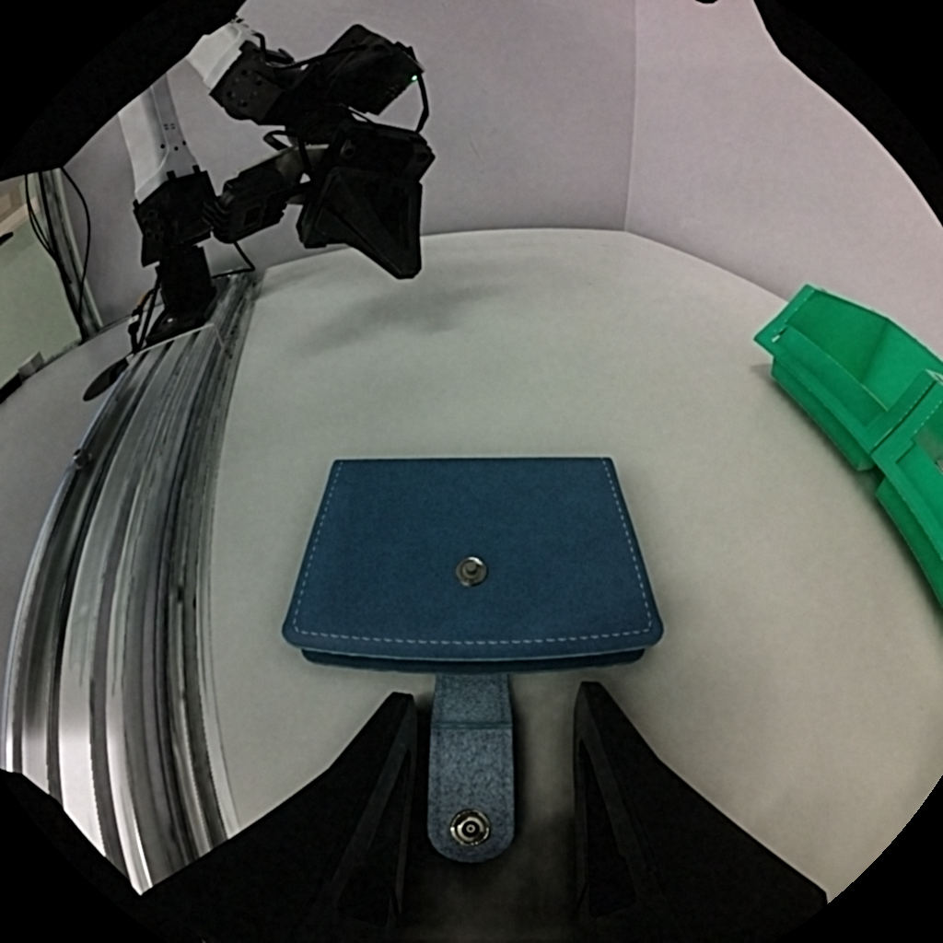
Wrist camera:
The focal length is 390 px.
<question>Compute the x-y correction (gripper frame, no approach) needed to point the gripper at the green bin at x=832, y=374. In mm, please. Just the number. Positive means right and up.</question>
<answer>213, 91</answer>
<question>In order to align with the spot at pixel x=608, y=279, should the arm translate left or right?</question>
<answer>right</answer>
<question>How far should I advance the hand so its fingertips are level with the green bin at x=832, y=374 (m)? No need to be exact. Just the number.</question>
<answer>0.11</answer>
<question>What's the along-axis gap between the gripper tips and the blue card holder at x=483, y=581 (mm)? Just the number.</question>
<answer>26</answer>
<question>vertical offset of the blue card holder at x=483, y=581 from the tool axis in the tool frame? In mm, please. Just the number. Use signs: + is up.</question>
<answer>25</answer>
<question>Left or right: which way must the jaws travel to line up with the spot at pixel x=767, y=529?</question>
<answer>right</answer>
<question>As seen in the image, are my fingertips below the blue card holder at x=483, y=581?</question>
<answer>yes</answer>
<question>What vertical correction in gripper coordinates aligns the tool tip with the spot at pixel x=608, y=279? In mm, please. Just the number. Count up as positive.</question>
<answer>163</answer>
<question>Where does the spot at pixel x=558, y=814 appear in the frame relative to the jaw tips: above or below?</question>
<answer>below</answer>
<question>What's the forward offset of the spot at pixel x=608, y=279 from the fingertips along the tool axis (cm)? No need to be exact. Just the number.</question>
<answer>36</answer>
